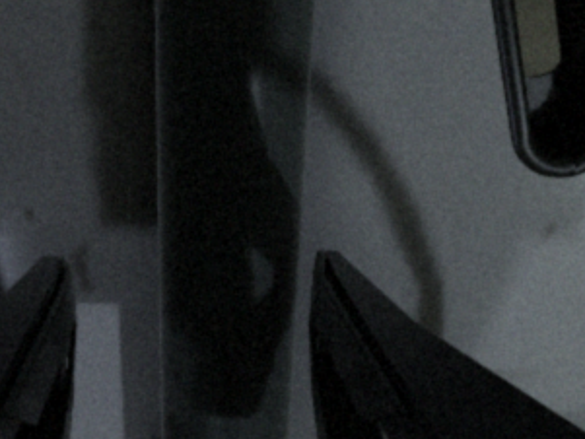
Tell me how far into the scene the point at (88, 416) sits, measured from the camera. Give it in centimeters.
It's about 20.3cm away.
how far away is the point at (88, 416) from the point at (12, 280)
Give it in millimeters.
Estimated: 37mm.
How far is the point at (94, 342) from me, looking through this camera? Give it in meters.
Maybe 0.195m.
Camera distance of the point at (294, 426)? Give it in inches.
8.2in from the camera.
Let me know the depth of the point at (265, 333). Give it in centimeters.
Depth: 16.9cm.
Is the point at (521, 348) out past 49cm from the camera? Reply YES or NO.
NO
